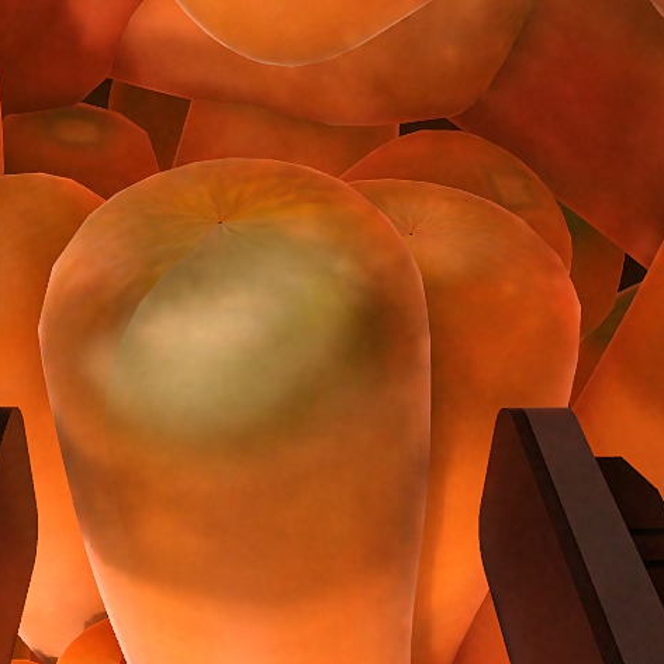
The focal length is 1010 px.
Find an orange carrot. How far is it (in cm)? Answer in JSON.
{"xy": [279, 332], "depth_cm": 8.7}
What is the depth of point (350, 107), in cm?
16.4
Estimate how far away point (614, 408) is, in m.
0.137
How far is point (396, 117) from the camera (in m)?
0.165
